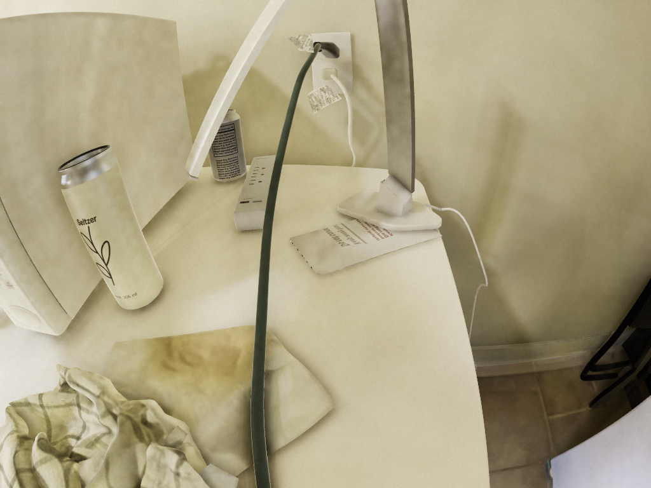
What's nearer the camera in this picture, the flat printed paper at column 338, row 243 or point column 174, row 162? Pretty sure it's the flat printed paper at column 338, row 243.
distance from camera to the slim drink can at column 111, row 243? Around 189 millimetres.
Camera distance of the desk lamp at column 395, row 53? 230 millimetres.
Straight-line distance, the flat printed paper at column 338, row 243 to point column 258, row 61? Estimated: 386 millimetres.
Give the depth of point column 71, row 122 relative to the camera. 178 millimetres.
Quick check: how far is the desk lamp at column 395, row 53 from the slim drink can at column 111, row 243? Just about 315 millimetres.
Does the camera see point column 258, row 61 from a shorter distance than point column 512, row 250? Yes
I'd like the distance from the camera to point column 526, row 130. Close to 440 millimetres.
